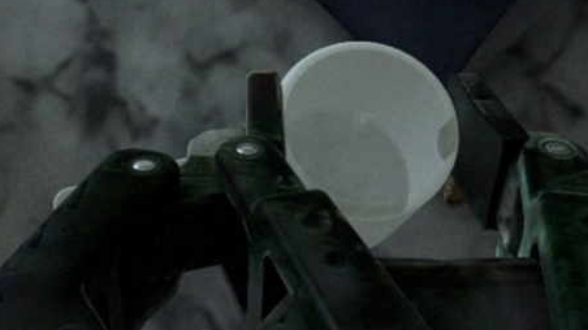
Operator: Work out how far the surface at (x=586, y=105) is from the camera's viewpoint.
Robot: Roughly 22 centimetres
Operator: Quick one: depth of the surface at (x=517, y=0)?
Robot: Roughly 16 centimetres
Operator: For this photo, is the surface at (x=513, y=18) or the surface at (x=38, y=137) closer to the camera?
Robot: The surface at (x=513, y=18)
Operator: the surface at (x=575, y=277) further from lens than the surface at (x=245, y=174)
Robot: No
